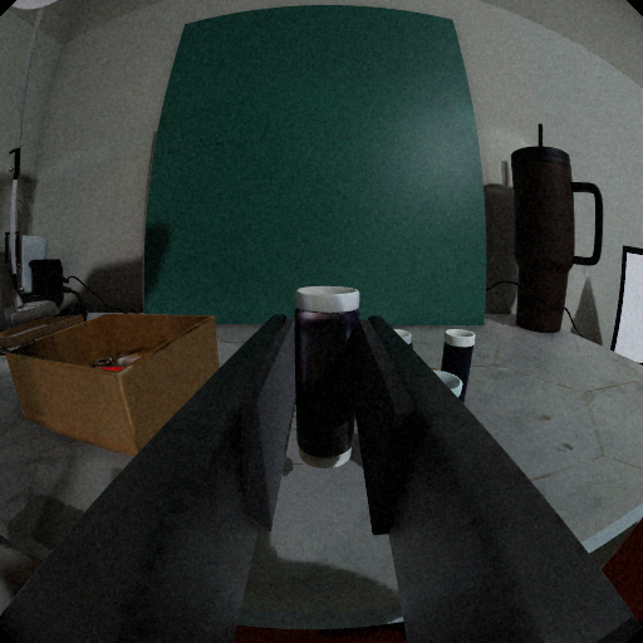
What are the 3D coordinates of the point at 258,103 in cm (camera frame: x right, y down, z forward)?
(-9.7, -33.3, 37.7)

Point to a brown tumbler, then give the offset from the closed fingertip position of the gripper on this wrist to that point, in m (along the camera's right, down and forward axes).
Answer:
(550,217), offset (0.310, -0.154, 0.225)

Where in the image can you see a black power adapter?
[45, 276]

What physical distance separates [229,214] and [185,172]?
0.106 m

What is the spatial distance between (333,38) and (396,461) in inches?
23.31

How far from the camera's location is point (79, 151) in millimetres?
415

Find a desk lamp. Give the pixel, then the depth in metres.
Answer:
(43, 308), 0.391 metres

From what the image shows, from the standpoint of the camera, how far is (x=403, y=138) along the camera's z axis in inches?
14.97

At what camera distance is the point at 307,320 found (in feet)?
0.271

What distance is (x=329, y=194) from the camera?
0.392 m

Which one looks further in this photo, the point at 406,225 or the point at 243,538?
the point at 406,225

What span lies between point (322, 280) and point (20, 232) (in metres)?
0.675

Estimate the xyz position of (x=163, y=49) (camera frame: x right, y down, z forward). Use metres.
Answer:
(-0.308, -0.531, 0.370)

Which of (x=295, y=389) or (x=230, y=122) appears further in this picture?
(x=230, y=122)

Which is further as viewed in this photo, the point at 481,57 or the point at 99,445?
the point at 481,57

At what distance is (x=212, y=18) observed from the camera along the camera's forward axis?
1.146ft

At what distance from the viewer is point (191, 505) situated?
22 mm

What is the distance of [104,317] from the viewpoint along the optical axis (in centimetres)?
24.0

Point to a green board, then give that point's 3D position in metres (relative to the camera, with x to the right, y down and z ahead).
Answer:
[299,196], at (-0.030, -0.171, 0.393)

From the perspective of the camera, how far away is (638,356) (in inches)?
13.02

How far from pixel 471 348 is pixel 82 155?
28.27 inches
